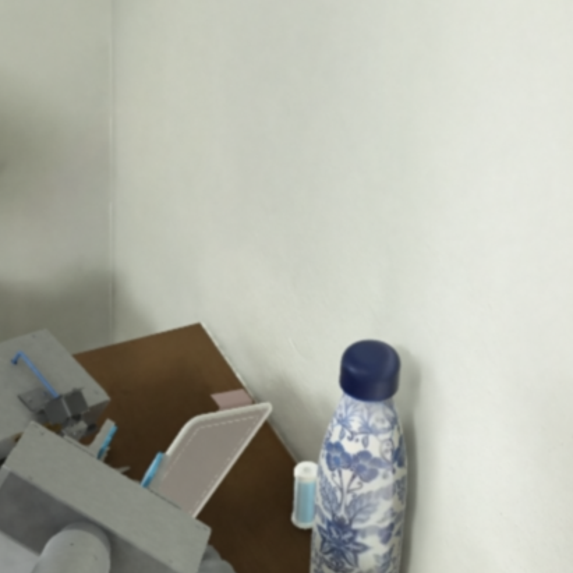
Q: Which of the two, the blue floral bottle located at [371, 503] or the point at [137, 315], is further from the camera?
A: The point at [137, 315].
Q: How much distance lies between the point at [187, 296] and the blue floral bottle located at [371, 503], point to point?
A: Around 1.7 ft.
Q: Figure out whether the point at [155, 374] or the point at [451, 356] is nearer the camera.
A: The point at [451, 356].
Q: Range to the point at [358, 456]?
A: Around 5.1 ft.
Q: What depth does the camera see the point at [531, 520] at?
A: Around 4.7 ft.
Q: Guess how far the point at [544, 480] is from the lens.
A: Around 4.6 ft.
Q: How far off is the point at [187, 296] from whoever took this picture?
A: Around 6.6 ft.
